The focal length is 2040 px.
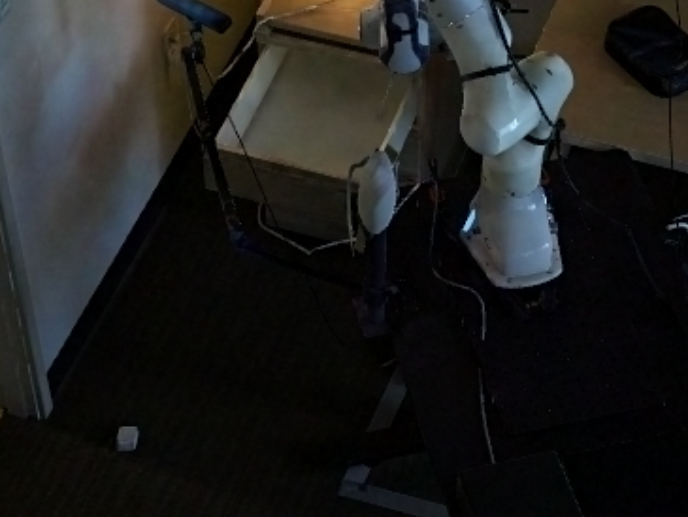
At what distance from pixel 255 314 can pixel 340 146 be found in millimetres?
582

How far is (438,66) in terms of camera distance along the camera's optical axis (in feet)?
14.979

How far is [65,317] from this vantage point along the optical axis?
468.3cm

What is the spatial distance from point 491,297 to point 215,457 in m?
0.997

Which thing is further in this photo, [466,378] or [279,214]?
[279,214]

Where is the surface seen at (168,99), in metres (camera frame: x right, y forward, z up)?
(-0.427, 4.977, 0.388)

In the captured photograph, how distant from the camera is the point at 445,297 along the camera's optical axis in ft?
12.802

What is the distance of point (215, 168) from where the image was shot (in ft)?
12.998

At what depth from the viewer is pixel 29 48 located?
13.485 ft

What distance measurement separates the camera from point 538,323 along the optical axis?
384.4cm

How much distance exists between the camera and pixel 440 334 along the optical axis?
151.17 inches

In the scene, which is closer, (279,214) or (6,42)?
(6,42)

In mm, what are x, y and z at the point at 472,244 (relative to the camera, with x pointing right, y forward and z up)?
(246, 3923, 27)

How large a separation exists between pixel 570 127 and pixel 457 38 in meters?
0.636

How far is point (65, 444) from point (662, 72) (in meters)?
1.577

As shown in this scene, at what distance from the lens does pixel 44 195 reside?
4380 millimetres
